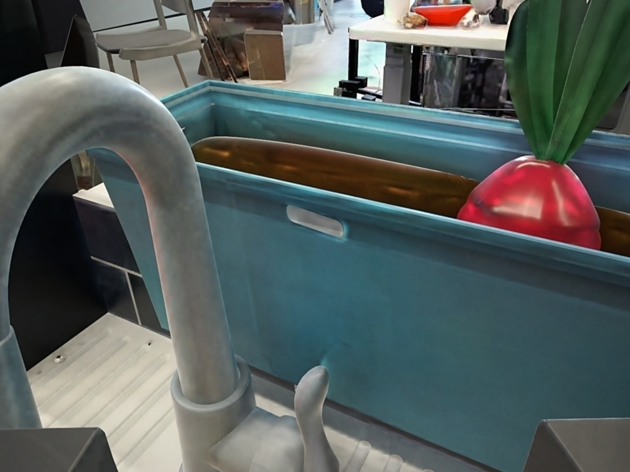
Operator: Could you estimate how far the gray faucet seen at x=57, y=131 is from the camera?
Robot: 107 mm
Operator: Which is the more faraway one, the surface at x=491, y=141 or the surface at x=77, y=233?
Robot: the surface at x=77, y=233
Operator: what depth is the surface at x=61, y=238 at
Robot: 327 mm
